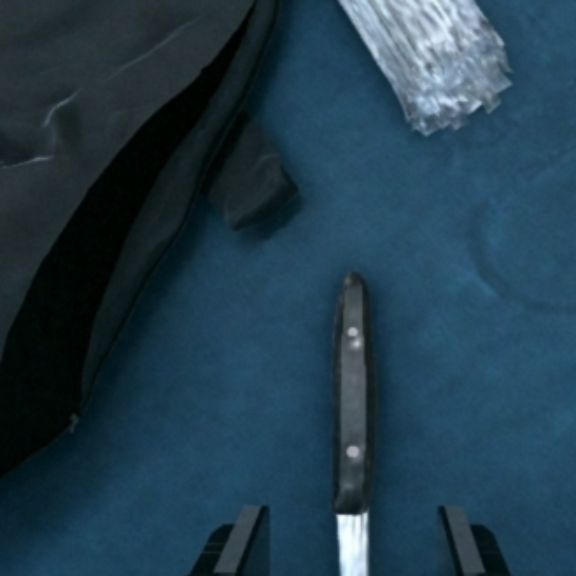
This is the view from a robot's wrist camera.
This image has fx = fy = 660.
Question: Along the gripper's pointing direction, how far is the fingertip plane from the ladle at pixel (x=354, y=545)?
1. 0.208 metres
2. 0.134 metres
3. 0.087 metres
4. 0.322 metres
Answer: 3. 0.087 metres

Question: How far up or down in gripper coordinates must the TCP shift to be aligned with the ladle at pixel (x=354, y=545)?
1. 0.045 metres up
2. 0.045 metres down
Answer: 2. 0.045 metres down

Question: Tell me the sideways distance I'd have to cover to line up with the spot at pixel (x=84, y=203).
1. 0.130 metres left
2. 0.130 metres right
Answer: 1. 0.130 metres left

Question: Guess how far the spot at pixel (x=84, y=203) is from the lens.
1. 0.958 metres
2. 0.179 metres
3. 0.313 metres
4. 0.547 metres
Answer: 3. 0.313 metres

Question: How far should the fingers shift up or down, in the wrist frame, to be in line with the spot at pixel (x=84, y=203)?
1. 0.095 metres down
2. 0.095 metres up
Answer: 2. 0.095 metres up

